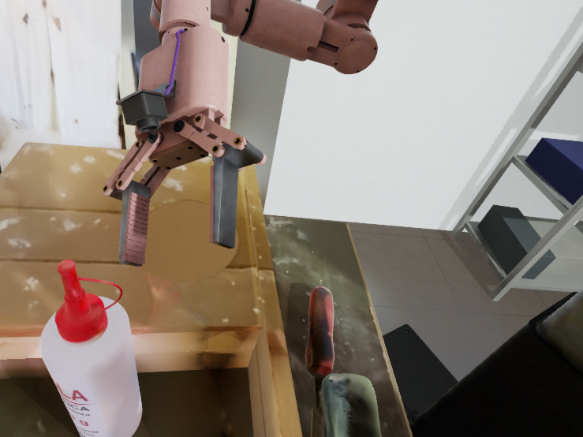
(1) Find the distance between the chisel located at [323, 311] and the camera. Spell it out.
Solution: Four hundred eighty-five millimetres
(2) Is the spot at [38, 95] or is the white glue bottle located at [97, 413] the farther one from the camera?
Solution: The spot at [38, 95]
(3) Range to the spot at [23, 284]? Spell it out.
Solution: Three hundred twenty millimetres
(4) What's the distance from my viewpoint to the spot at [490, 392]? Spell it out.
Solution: Five hundred fifty-five millimetres
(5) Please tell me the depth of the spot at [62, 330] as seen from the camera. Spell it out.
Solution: Two hundred twenty-six millimetres
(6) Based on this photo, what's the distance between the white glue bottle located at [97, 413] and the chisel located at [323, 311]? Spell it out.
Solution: Two hundred eighty-three millimetres
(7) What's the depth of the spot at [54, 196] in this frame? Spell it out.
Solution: Four hundred seven millimetres
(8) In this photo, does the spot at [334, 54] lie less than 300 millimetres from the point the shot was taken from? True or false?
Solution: False
